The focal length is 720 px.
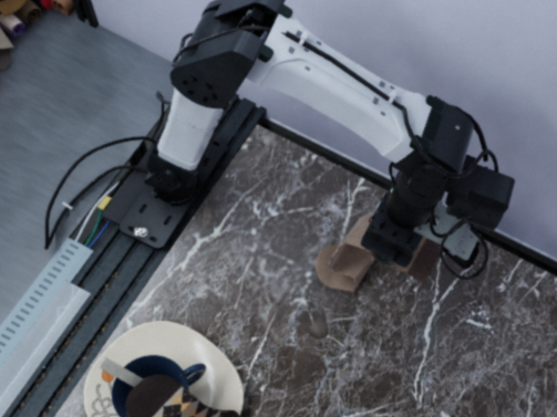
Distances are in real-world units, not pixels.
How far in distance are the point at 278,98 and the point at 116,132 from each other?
0.252 metres

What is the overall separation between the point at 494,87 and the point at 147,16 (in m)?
0.550

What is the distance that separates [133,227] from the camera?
1.077 m

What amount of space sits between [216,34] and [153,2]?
1.376 ft

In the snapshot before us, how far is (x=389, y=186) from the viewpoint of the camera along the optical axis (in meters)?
1.170

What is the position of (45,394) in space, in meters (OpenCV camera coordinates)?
(-0.302, 0.246, 0.991)

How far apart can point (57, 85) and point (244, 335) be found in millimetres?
494

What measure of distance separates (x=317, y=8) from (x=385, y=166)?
317 millimetres

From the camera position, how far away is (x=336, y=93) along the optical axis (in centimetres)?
70.7

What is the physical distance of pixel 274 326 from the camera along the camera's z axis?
3.388 feet

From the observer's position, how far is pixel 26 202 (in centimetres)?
110.6

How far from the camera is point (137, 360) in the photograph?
3.007 feet

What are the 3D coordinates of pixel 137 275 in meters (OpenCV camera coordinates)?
(-0.198, 0.098, 1.072)

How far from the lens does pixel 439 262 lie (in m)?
1.078

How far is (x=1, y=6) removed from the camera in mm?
1182

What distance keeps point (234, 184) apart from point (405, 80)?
32.7 cm

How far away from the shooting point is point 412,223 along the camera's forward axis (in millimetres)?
871

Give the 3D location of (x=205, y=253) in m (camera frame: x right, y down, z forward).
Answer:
(-0.104, 0.067, 1.078)
